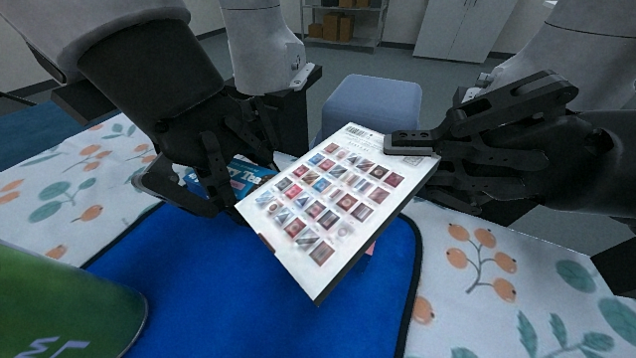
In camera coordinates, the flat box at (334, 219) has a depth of 13.7 cm.
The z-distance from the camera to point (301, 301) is 17.9 cm.
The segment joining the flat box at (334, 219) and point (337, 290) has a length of 9.0 cm.
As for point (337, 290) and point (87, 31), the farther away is point (337, 290).
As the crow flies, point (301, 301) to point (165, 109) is 18.5 cm.
